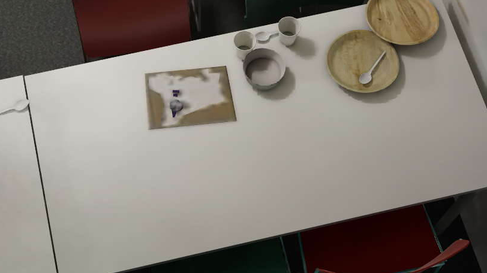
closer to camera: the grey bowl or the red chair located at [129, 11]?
the grey bowl
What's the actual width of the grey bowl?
~0.14 meters
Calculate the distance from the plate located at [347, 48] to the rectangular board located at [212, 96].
~0.51 meters
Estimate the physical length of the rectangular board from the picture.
~0.29 meters
